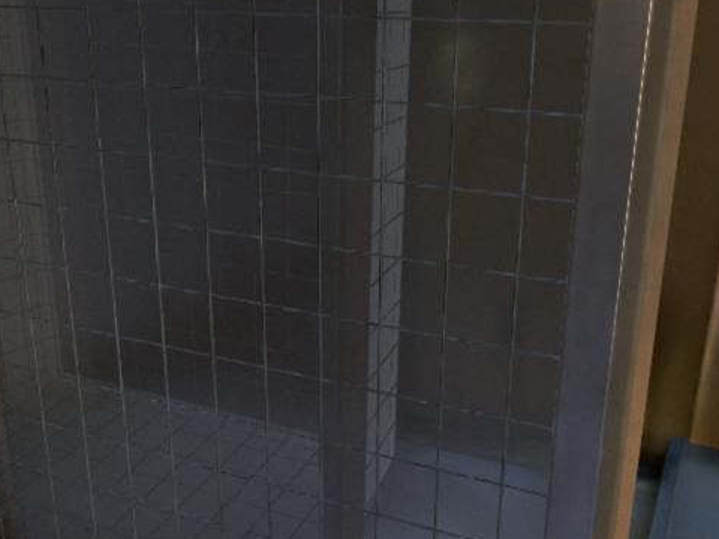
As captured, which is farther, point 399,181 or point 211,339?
point 211,339

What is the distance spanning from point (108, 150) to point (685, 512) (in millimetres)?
582

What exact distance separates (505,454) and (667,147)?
0.824 feet

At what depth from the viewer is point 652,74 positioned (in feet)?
0.488

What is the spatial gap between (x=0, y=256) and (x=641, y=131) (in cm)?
43.4

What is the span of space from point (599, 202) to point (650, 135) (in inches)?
0.60

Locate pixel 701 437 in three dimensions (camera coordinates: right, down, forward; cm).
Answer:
(35.3, 17.4, 84.5)

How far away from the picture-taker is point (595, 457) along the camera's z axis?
6.71 inches

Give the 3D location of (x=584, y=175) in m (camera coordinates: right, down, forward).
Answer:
(0.042, -0.018, 0.157)

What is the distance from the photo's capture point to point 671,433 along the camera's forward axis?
0.865m

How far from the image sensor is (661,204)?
0.164m

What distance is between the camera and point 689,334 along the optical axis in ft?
2.724

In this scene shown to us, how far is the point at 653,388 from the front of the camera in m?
0.861

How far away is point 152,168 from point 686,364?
617mm

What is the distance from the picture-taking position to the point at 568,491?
0.575ft

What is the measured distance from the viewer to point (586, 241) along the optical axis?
6.29 inches

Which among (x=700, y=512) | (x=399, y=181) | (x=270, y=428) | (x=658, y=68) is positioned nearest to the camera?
(x=658, y=68)

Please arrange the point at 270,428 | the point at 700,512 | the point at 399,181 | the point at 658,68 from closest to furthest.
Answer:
the point at 658,68 → the point at 399,181 → the point at 270,428 → the point at 700,512

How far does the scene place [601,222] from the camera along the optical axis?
0.516 ft

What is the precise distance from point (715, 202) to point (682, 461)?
257 mm

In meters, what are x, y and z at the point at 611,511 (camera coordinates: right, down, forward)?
(0.054, 0.051, 0.174)

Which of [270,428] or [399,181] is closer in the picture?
[399,181]

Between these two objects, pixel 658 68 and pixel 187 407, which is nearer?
pixel 658 68
